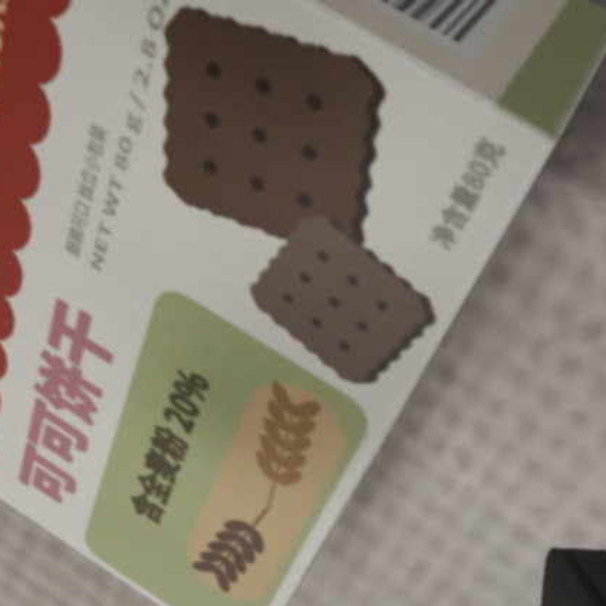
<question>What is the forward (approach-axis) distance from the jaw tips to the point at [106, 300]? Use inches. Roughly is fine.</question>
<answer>Approximately 2 inches.</answer>
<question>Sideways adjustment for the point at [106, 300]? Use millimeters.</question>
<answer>Maybe 25 millimeters left.</answer>
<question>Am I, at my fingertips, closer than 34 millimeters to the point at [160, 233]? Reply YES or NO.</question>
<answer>NO</answer>
